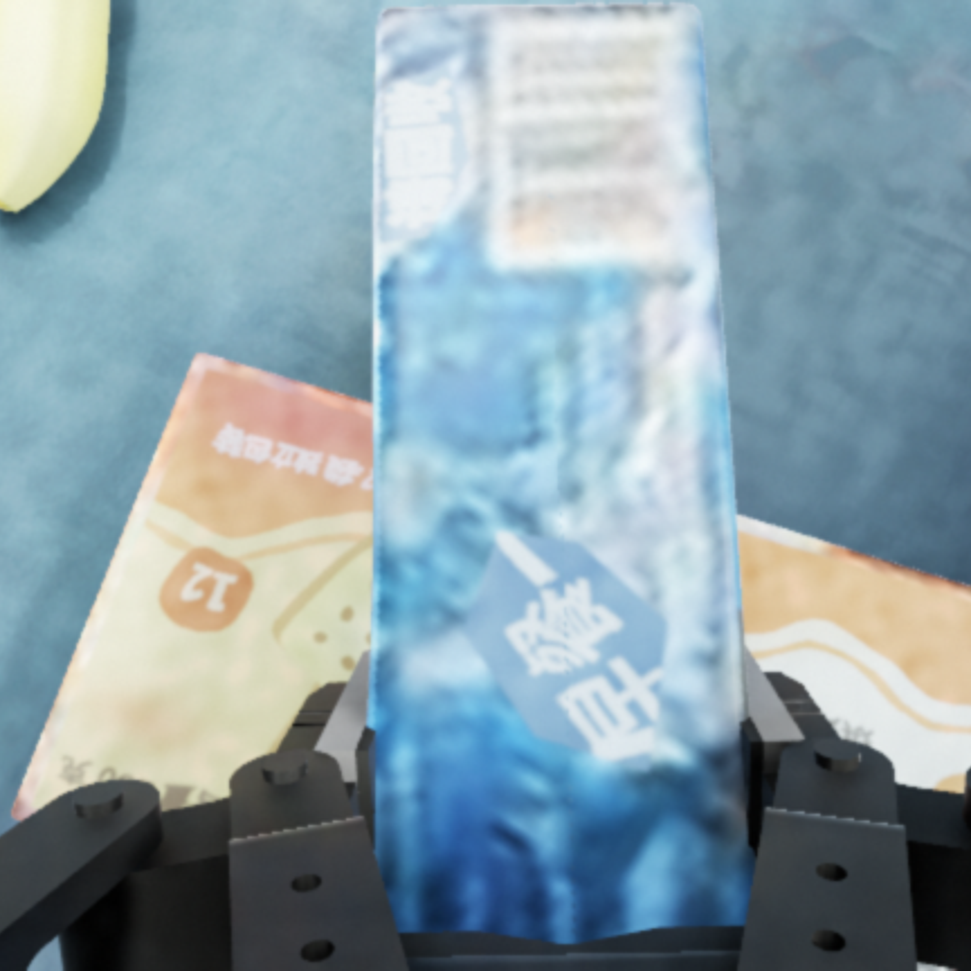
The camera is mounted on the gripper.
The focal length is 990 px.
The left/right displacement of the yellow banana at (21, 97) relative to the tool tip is 12.5 cm left.
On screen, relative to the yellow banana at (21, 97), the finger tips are lower.
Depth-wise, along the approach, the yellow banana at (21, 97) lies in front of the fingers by 10.7 cm.
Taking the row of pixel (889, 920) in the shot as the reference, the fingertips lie above it.
